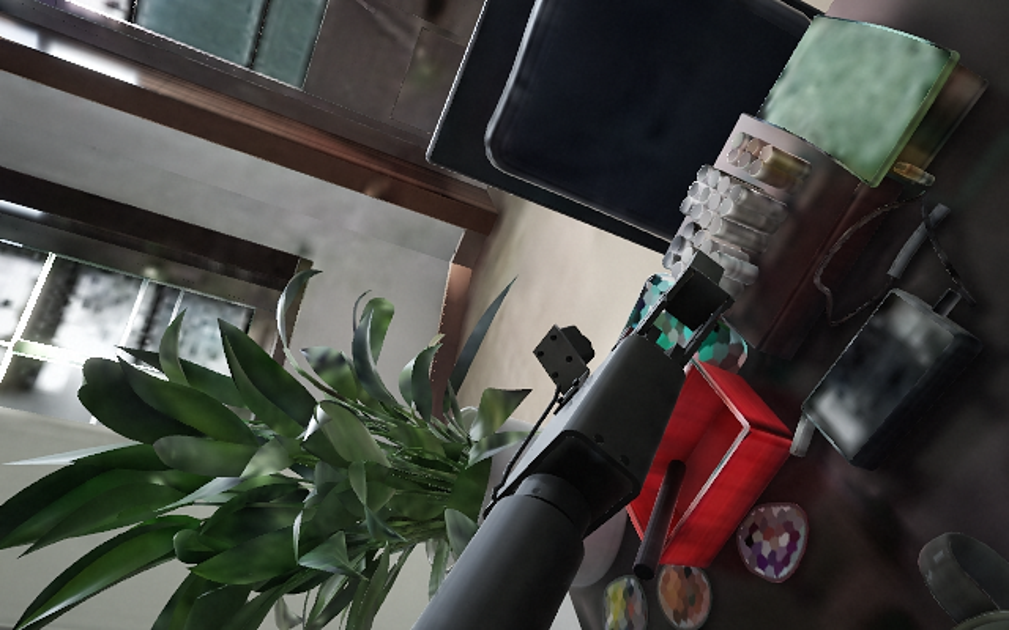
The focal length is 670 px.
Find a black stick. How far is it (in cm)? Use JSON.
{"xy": [651, 536], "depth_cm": 50.9}
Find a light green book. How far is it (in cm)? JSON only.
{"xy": [852, 65], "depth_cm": 49.0}
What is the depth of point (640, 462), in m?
0.298
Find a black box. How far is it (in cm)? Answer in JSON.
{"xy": [886, 375], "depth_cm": 42.0}
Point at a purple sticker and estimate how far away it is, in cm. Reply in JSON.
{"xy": [770, 541], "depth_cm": 49.2}
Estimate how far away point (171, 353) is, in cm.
59.1
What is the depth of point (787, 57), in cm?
93.3
